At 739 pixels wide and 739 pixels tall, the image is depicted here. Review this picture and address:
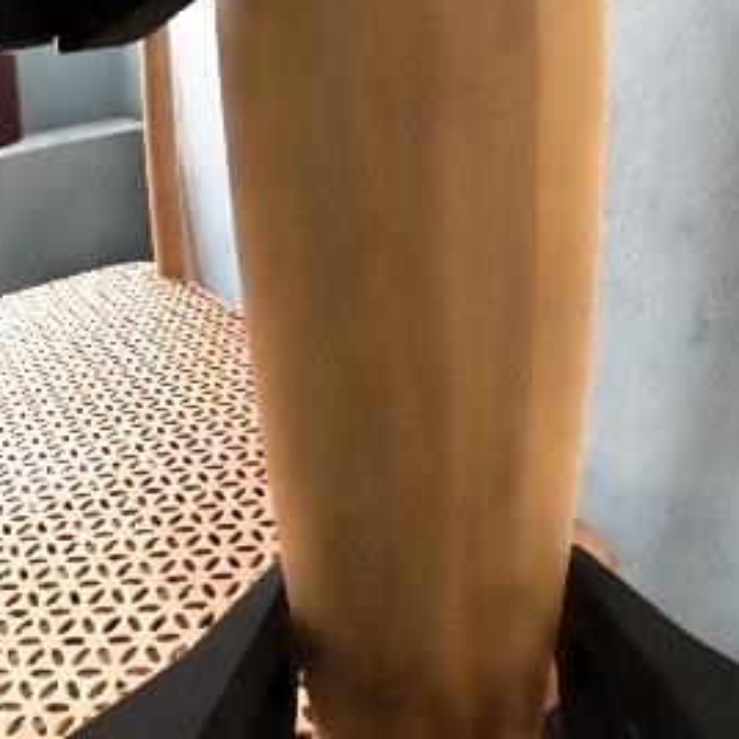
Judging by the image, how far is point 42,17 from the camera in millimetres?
94

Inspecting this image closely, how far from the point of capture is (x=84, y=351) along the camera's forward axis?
27.52 inches

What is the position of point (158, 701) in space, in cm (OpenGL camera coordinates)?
(-2.1, -3.2, -6.2)

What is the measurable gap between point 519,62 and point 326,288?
0.079ft

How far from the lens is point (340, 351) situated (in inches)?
2.43

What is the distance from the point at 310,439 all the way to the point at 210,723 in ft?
0.095

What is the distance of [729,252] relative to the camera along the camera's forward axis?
0.356 meters

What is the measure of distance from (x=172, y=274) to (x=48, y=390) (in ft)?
0.970

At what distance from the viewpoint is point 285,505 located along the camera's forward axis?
0.077 m

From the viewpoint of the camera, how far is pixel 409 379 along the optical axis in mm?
61

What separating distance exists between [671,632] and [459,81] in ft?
0.196

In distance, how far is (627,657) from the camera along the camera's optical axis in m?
0.069

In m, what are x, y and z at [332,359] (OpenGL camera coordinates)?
(-0.003, 0.001, -0.062)

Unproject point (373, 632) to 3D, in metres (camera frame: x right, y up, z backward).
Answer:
(0.000, -0.030, -0.077)

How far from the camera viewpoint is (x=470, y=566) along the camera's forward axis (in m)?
0.071

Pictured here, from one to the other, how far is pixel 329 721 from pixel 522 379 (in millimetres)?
60

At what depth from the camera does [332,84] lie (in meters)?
0.051
